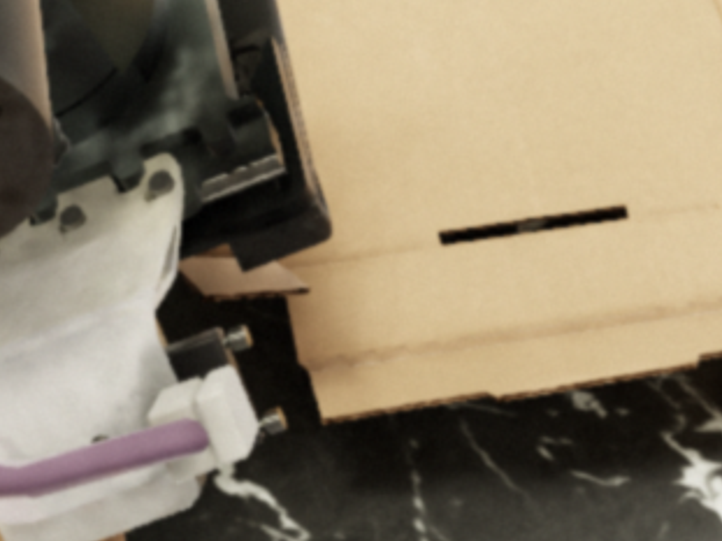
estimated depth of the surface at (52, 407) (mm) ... 427
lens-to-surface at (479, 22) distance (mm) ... 610
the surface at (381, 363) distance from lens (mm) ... 533
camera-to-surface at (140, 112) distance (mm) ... 465
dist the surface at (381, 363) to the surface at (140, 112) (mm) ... 102
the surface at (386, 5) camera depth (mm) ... 615
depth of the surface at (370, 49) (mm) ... 604
